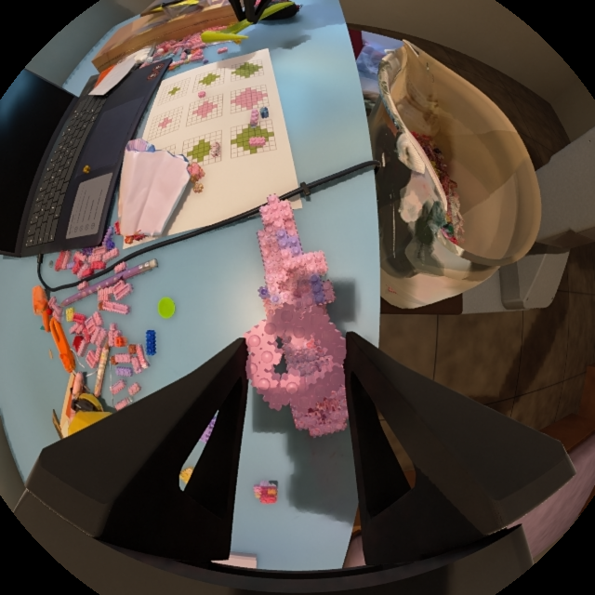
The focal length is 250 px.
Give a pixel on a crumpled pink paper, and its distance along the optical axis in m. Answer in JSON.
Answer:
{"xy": [147, 176], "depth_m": 0.197}

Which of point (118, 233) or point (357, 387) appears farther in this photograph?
point (118, 233)

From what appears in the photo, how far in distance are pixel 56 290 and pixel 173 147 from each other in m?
0.232

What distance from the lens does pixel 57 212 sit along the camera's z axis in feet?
0.678

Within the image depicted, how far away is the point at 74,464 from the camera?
0.019 m

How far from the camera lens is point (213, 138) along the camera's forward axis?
21.5 cm

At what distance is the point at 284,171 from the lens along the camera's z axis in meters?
0.210

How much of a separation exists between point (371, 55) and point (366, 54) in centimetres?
1.7

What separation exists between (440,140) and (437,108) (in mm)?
76

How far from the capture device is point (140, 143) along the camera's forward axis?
0.202 m

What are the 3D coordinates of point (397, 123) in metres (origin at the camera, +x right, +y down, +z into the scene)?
(0.085, -0.149, 0.161)

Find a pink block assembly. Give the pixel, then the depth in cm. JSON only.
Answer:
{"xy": [301, 330], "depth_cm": 8.6}

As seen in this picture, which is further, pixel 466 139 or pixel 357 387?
pixel 466 139

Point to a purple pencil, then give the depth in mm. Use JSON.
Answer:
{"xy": [136, 271], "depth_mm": 201}

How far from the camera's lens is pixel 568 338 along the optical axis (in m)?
0.894

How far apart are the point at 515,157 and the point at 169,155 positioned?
0.438m

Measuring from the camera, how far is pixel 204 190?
0.210 metres

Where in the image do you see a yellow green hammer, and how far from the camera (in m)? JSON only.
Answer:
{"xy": [217, 36], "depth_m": 0.160}

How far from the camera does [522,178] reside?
0.671 ft

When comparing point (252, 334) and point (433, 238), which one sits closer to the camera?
point (252, 334)

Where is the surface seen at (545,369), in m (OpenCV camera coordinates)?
(1.484, 0.432, 0.890)
